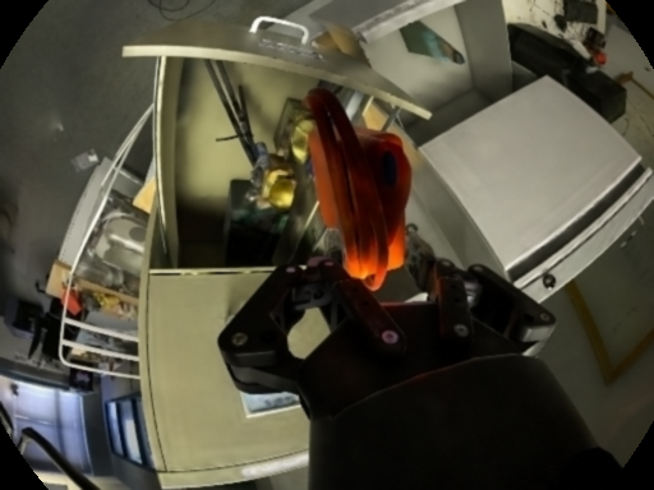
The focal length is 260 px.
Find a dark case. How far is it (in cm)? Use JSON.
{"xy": [261, 230], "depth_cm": 63.3}
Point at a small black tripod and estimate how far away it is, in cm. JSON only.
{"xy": [261, 153], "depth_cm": 37.8}
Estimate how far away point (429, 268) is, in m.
0.134
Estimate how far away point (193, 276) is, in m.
0.384
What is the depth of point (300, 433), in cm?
29.5
